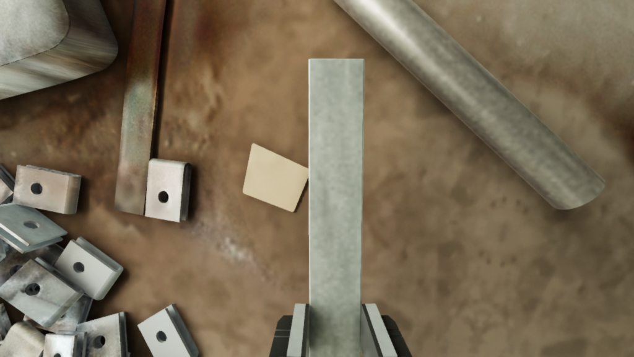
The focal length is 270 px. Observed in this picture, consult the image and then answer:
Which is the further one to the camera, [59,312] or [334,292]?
[59,312]

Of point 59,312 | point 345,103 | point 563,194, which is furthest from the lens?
point 59,312

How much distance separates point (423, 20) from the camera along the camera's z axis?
0.483 feet

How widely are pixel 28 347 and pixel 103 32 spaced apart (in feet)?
0.755

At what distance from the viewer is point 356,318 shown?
12.9 cm

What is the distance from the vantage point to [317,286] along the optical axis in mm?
128

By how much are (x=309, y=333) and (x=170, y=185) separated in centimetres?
13.7

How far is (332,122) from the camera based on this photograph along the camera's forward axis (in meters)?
0.122

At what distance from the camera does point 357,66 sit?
0.120 m

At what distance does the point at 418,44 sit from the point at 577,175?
108mm

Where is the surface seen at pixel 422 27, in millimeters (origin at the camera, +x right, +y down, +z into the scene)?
(56, -80, 147)

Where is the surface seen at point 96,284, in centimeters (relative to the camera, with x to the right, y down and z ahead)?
(-16.6, 8.0, 20.7)

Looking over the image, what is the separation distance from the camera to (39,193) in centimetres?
20.8

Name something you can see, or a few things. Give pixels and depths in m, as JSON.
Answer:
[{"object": "hammer", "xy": [563, 188], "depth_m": 0.148}, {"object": "grey flat steel bar", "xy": [342, 263], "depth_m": 0.127}, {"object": "beige cardboard scrap", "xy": [262, 171], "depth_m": 0.186}, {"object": "closed bracket", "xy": [46, 309], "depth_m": 0.194}, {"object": "flat steel strip", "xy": [137, 169], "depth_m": 0.203}]

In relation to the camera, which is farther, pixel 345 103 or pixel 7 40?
pixel 7 40

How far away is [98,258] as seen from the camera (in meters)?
0.205

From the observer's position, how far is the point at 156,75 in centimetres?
19.7

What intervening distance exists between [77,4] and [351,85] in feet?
0.617
